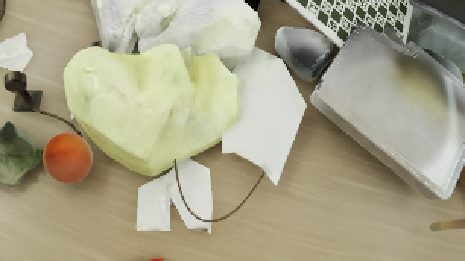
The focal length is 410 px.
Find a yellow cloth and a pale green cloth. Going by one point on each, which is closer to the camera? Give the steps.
Yellow cloth: at (120, 97), depth ≈ 48.2 cm
Pale green cloth: at (215, 11), depth ≈ 62.2 cm
Depths: 48.2 < 62.2
Answer: yellow cloth
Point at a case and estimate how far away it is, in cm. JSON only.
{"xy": [420, 116], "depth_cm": 63.8}
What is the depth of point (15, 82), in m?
0.534
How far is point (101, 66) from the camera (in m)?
0.489
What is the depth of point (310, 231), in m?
0.609
